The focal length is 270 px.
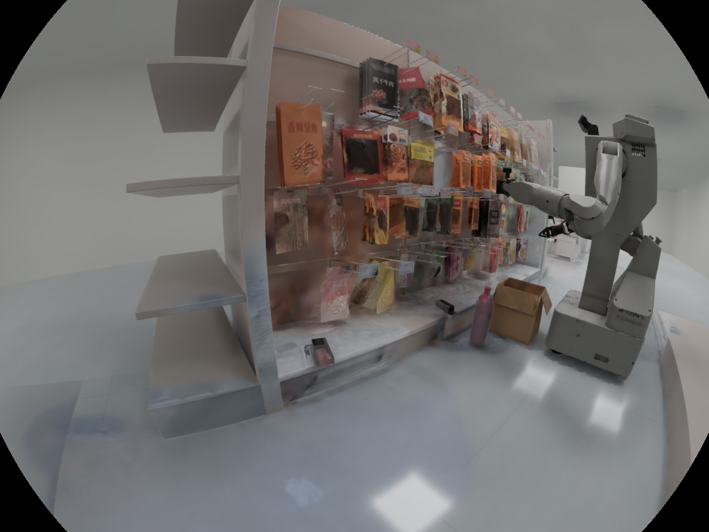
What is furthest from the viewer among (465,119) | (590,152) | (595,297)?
(465,119)

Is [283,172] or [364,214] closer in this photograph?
[283,172]

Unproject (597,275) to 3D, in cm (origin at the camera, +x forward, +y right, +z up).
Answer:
(90.9, 114.3, -4.4)

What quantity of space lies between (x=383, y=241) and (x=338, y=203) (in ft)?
0.829

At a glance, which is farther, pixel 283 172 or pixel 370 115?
pixel 370 115

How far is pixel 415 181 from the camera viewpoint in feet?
3.958

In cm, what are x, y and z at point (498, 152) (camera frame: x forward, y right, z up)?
(167.3, 106.4, 83.4)

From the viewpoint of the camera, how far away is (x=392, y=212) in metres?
1.202

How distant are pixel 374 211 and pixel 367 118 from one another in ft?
1.363

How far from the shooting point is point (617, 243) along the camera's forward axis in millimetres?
803

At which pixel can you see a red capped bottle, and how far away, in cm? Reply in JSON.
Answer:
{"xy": [482, 310], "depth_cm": 114.4}

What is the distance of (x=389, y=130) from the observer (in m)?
1.020

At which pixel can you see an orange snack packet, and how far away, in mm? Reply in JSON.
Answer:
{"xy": [465, 167], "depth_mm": 1429}

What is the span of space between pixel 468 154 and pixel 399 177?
659mm

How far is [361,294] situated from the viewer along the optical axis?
1.129 m

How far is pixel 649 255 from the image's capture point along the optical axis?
2.274 ft

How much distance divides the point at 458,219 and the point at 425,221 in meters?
0.297

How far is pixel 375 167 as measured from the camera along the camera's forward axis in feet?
3.507

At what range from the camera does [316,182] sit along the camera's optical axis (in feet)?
2.832
